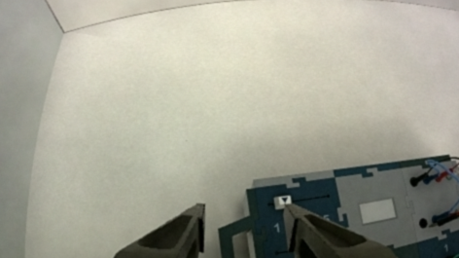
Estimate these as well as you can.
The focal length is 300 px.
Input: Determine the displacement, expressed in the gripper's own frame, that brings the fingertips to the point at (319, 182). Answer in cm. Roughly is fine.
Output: 10 cm right, 8 cm down, 18 cm forward.
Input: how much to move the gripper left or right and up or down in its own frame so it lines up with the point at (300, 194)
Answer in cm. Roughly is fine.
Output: 8 cm right, 9 cm down.
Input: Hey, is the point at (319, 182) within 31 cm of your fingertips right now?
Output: Yes.
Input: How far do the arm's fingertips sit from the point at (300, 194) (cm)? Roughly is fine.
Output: 21 cm.
